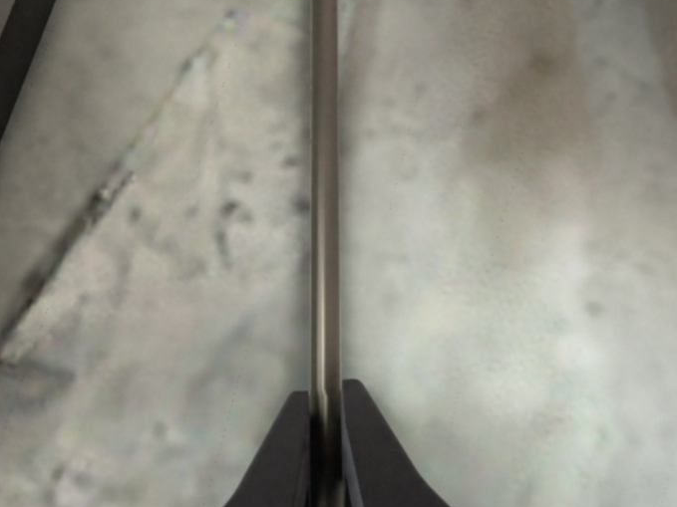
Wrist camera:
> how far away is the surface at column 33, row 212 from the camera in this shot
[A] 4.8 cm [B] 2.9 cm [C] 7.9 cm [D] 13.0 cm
[D] 13.0 cm
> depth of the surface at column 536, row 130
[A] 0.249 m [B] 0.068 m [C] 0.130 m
[C] 0.130 m
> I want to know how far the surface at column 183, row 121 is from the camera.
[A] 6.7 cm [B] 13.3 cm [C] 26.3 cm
[B] 13.3 cm
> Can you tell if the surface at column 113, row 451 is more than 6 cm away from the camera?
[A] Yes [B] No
[A] Yes
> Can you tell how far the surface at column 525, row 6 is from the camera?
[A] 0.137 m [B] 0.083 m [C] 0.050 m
[A] 0.137 m
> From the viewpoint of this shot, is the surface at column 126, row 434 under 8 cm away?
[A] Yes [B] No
[B] No
